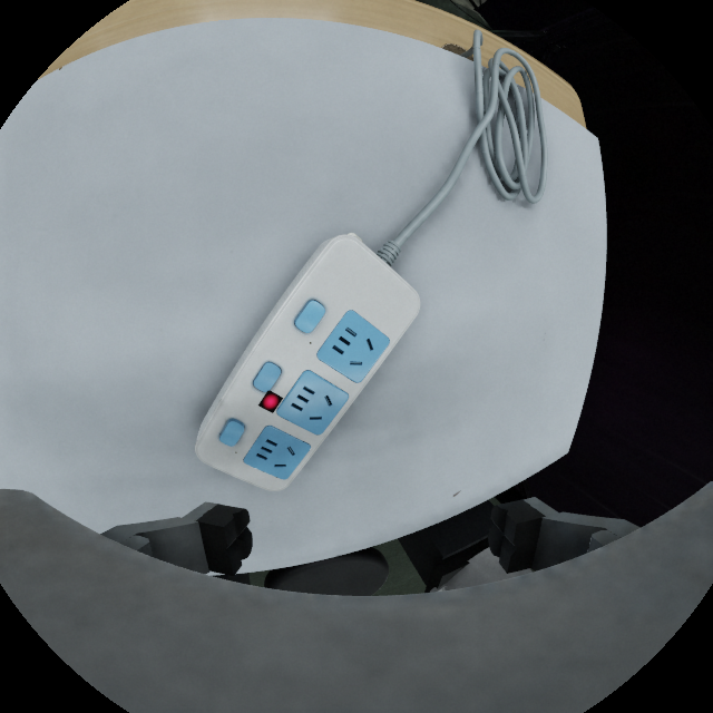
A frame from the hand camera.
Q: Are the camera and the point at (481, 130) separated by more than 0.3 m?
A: No.
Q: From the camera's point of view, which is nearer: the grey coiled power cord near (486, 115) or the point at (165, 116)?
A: The point at (165, 116).
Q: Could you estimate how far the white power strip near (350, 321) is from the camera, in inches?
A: 6 in.
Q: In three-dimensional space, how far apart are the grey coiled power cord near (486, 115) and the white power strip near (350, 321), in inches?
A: 8 in.
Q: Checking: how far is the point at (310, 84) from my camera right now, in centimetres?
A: 13 cm.
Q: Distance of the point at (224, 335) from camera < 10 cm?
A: No.
